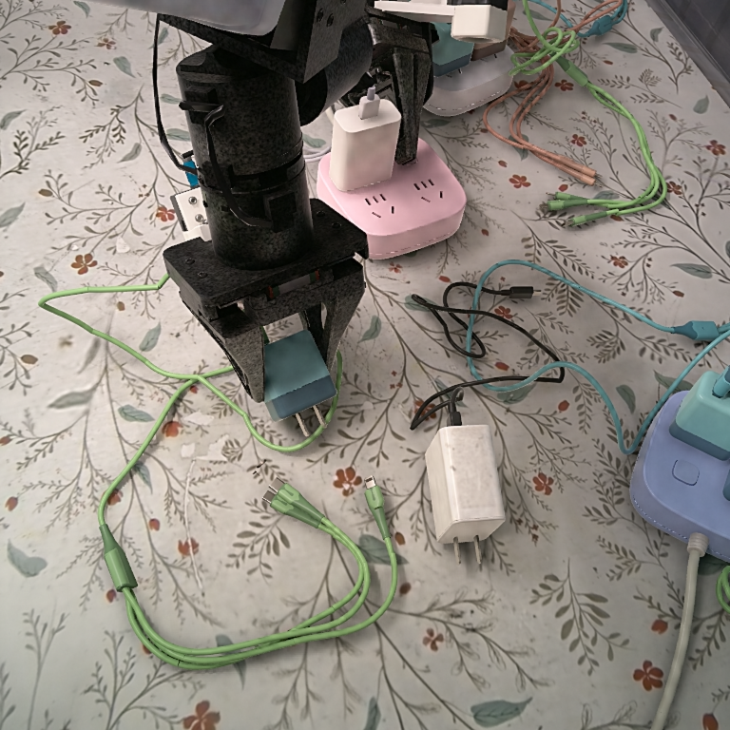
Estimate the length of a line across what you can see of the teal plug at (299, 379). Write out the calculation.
True size ~ 6.3 cm
Opposite edges: (296, 332), (303, 433)
Size in the image = sqrt((303 - 296)**2 + (433 - 332)**2) = 101 px
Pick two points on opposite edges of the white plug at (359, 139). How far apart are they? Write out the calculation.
True size ~ 4.8 cm
Opposite edges: (332, 137), (397, 142)
Size in the image = sqrt((397 - 332)**2 + (142 - 137)**2) = 65 px
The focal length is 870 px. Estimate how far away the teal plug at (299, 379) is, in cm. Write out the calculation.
Depth = focal length * true size / size in the image = 870 * 6.3 / 101 = 54.3 cm
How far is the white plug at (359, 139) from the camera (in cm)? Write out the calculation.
Depth = focal length * true size / size in the image = 870 * 4.8 / 65 = 64.2 cm
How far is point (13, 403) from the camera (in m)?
0.554
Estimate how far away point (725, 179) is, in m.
0.748
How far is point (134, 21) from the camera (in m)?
0.791
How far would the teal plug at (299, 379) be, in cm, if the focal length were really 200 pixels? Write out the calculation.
Depth = focal length * true size / size in the image = 200 * 6.3 / 101 = 12.5 cm
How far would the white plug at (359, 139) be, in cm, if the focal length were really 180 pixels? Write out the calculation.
Depth = focal length * true size / size in the image = 180 * 4.8 / 65 = 13.3 cm
